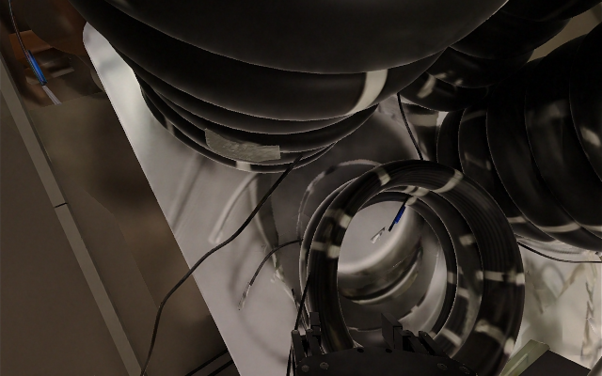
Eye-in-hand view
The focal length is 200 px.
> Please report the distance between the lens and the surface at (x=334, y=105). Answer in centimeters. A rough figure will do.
Looks like 12 centimeters.
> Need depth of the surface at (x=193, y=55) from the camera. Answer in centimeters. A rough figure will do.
About 10 centimeters.
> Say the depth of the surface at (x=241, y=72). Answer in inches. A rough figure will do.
I'd say 4 inches.
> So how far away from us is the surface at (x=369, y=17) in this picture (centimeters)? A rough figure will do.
About 7 centimeters.
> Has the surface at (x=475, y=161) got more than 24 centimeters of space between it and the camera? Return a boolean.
true
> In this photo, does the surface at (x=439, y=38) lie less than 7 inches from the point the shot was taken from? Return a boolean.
true
